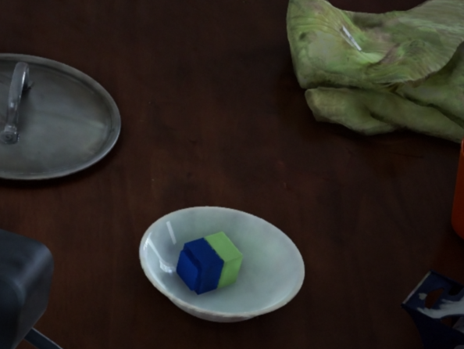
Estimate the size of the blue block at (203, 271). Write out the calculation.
Real size ≈ 4.4 cm
Edge pixels: (183, 247), (216, 287)
Size in the image = sqrt((216 - 183)^2 + (287 - 247)^2) = 52 px
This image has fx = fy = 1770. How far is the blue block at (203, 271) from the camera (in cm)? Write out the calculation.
Distance = focal length * real size / size in the image = 1770 * 4.4 / 52 = 149.8 cm
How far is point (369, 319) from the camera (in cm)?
146.6
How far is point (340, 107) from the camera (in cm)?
166.5
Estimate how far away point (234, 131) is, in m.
1.65
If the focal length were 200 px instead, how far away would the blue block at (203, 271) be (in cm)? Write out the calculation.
Distance = focal length * real size / size in the image = 200 * 4.4 / 52 = 16.9 cm
